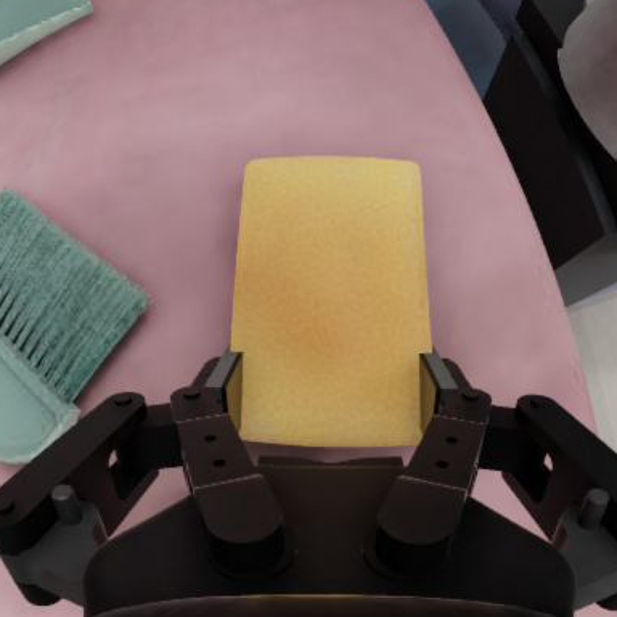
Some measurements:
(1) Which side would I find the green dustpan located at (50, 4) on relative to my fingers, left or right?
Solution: left
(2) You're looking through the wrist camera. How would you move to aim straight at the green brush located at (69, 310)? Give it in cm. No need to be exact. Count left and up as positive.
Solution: (12, 2)
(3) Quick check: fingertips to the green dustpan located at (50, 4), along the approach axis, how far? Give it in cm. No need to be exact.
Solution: 15
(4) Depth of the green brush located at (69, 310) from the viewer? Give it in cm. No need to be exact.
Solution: 17
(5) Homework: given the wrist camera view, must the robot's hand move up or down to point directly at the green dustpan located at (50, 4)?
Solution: up
